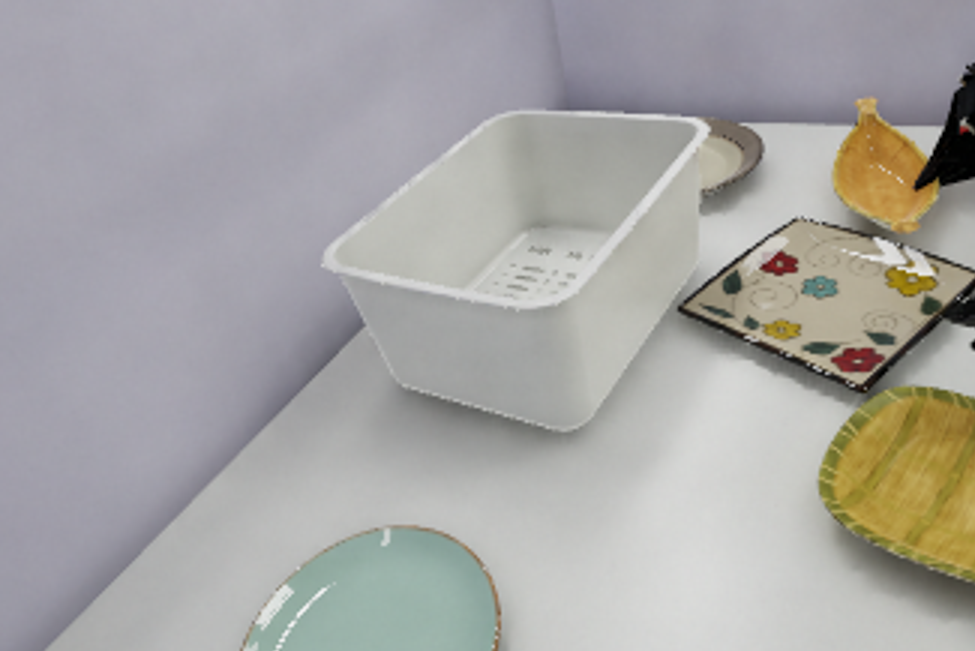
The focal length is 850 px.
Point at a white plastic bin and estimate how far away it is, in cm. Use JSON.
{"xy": [451, 265], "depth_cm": 95.5}
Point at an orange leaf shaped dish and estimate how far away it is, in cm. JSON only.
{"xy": [886, 181], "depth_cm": 100.8}
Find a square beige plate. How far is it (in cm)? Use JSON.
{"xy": [862, 310], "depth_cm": 82.3}
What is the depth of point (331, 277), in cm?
94.3
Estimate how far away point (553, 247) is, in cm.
102.0
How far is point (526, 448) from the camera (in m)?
0.772
